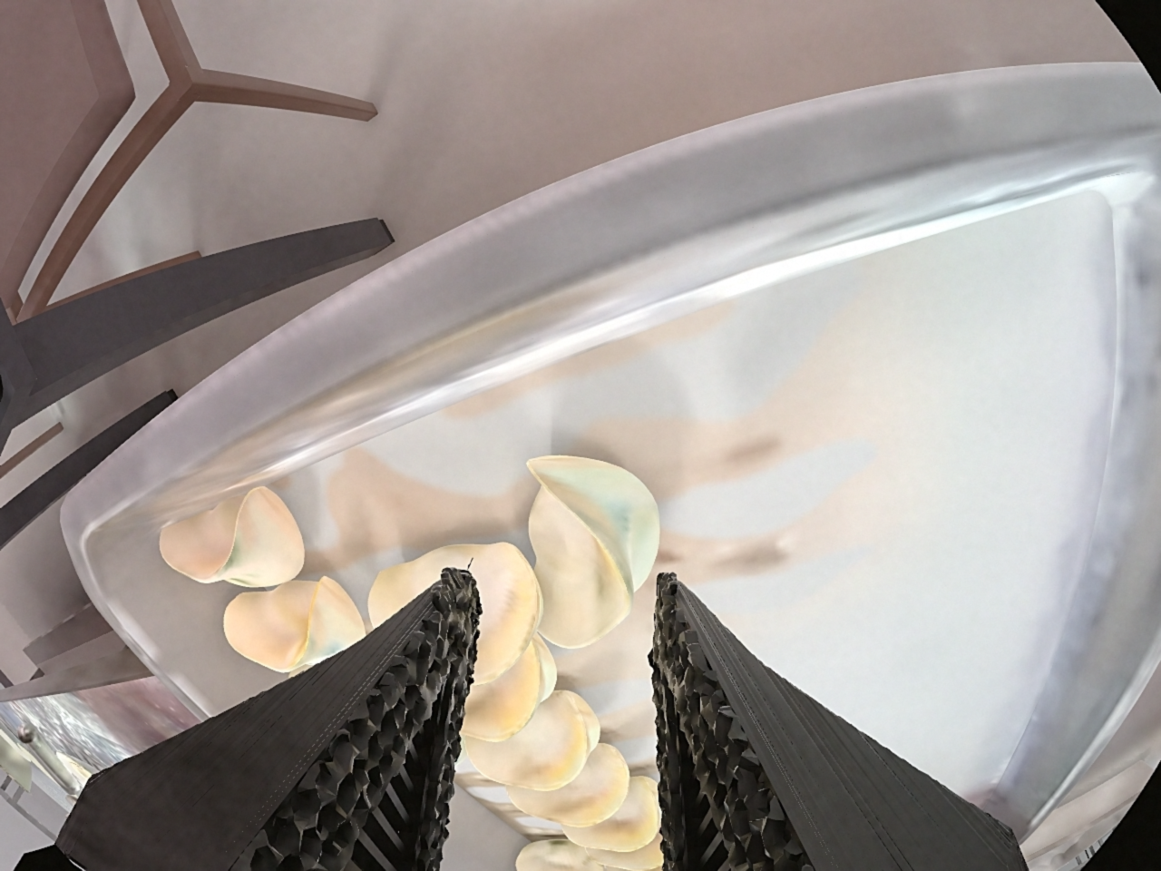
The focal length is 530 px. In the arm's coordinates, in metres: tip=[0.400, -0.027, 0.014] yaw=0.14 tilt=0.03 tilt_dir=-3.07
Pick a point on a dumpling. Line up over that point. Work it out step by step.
Dumpling: at (587, 539)
Where the gripper would land: (572, 531)
Error right in the picture: about 0.004 m
Error up in the picture: about -0.001 m
Picture right, in the arm's axes = (cos(yaw), sin(yaw)) = (cos(0.14), sin(0.14)) = (0.990, 0.140)
Picture up, in the arm's axes = (-sin(yaw), cos(yaw)) = (-0.140, 0.990)
Move = error right * picture right + error up * picture up = 0.004 * (0.990, 0.140) + (-0.001) * (-0.140, 0.990) = (0.004, 0.000) m
New position = tip + move = (0.400, -0.027) + (0.004, 0.000) = (0.404, -0.027) m
Length of the move = sqrt(0.004^2 + 0.000^2) = 0.004 m
Lined up before the move (within 0.02 m)? 0.004 < 0.02, so yes
